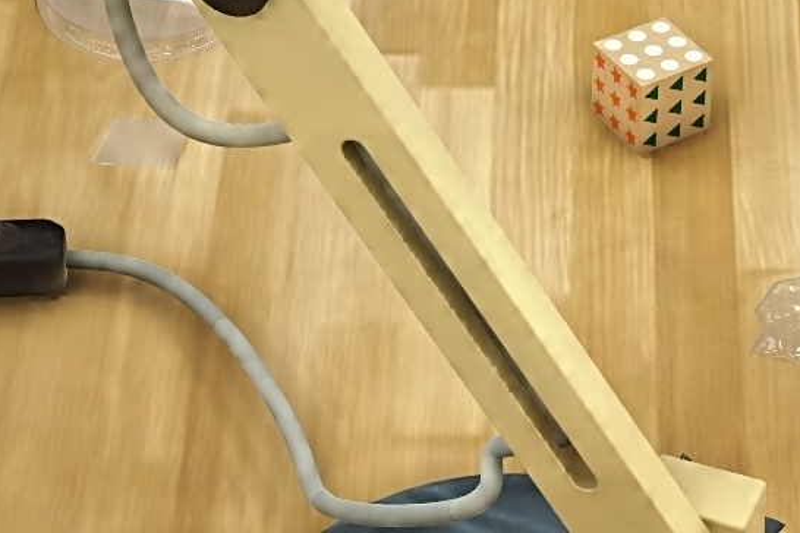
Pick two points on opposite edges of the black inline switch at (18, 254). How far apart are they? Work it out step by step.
Real size ≈ 2.5 cm
Endpoints: (18, 219), (18, 297)
Size in pixels = 297 − 219 = 78 px
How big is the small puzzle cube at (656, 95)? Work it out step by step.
Real size ≈ 4.1 cm
Endpoints: (632, 29), (673, 141)
Size in pixels = √((673 − 632)² + (141 − 29)²) = 119 px
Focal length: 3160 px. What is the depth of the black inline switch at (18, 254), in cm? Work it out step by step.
Depth = focal length × real size ÷ size in pixels = 3160 × 2.5 ÷ 78 = 101.3 cm
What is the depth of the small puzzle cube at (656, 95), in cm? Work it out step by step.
Depth = focal length × real size ÷ size in pixels = 3160 × 4.1 ÷ 119 = 108.9 cm
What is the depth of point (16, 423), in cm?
96.1
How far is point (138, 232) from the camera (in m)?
1.034
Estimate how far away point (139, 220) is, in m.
1.039
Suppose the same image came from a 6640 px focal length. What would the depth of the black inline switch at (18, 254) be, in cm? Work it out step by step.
Depth = focal length × real size ÷ size in pixels = 6640 × 2.5 ÷ 78 = 212.8 cm
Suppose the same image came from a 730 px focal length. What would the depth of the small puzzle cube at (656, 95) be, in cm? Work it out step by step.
Depth = focal length × real size ÷ size in pixels = 730 × 4.1 ÷ 119 = 25.2 cm
